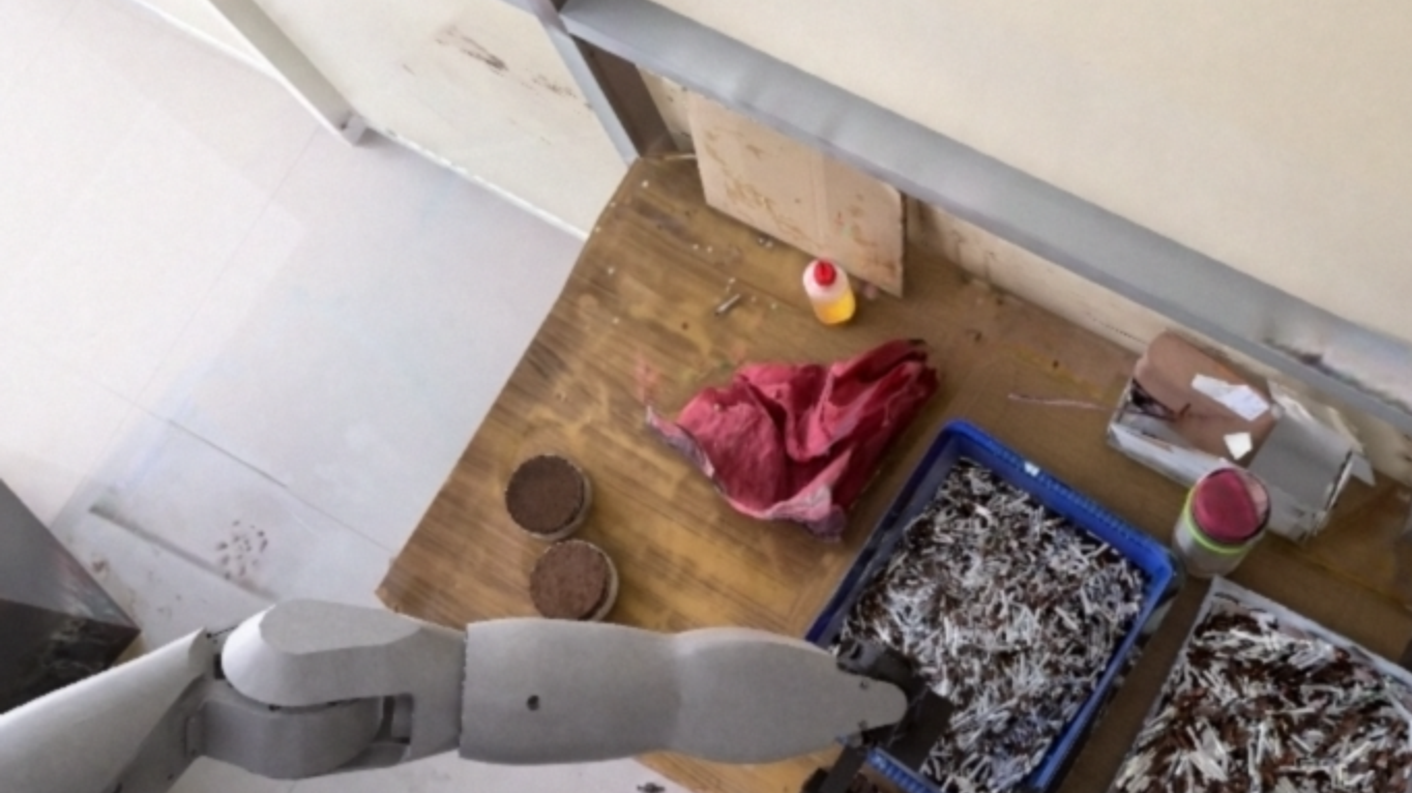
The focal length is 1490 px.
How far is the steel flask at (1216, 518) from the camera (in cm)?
124.2
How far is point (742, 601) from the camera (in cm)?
149.1
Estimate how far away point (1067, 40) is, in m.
1.017
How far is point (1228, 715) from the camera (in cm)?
135.4
